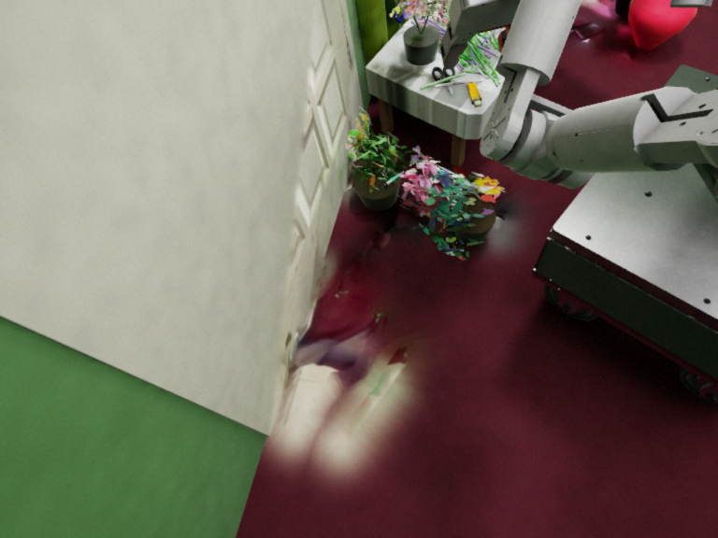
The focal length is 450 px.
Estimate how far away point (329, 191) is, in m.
1.27
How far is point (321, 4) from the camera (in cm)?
101.7
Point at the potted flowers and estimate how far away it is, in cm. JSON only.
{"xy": [420, 40], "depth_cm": 121.2}
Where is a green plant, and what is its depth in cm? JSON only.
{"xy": [372, 193], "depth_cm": 129.8}
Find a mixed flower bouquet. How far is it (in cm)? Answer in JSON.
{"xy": [476, 223], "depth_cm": 120.6}
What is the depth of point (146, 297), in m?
0.59
